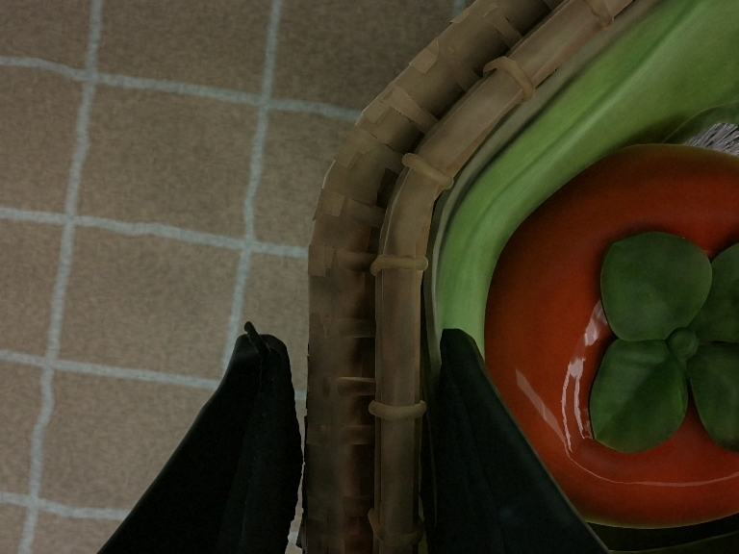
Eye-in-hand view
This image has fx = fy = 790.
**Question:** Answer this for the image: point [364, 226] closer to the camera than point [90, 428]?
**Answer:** Yes.

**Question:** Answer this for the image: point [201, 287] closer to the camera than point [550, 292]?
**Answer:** No.

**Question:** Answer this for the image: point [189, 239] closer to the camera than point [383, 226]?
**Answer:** No.

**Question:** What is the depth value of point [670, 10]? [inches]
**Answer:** 3.8 inches.

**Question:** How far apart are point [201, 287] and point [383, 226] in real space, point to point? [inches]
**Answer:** 5.1 inches.

